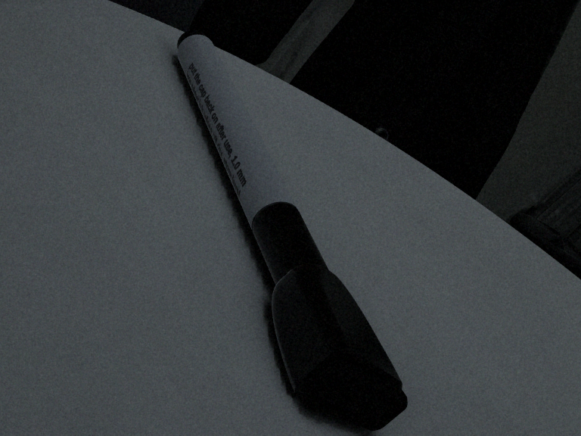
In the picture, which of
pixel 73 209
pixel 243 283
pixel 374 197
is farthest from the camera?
pixel 374 197

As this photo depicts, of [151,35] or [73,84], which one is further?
[151,35]

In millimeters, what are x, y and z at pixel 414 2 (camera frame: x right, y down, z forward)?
(70, -122, 486)

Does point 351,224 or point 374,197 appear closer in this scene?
point 351,224

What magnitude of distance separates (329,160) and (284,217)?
3.51 inches

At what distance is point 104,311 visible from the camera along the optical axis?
0.119 metres

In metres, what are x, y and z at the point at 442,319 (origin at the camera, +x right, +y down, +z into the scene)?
(0.038, 0.025, 0.213)

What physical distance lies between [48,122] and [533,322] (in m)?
0.175

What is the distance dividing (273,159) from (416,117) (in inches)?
16.87

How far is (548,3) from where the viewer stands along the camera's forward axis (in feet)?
1.829

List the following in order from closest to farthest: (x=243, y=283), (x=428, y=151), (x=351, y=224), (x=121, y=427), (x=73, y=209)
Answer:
1. (x=121, y=427)
2. (x=73, y=209)
3. (x=243, y=283)
4. (x=351, y=224)
5. (x=428, y=151)

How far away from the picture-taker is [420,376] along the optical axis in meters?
0.177

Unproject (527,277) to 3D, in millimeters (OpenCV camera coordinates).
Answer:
(85, 21, 308)

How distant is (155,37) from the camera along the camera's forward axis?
226 millimetres

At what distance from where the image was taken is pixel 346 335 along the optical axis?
5.36 inches

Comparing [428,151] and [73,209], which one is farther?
[428,151]

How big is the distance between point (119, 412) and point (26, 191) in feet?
0.134

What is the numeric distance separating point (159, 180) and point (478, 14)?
1.407 feet

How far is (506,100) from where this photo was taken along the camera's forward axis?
58.0 centimetres

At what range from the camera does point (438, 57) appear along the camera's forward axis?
0.565 metres

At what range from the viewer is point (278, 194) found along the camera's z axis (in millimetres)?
169

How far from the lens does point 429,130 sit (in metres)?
0.621

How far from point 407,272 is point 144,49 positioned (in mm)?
88
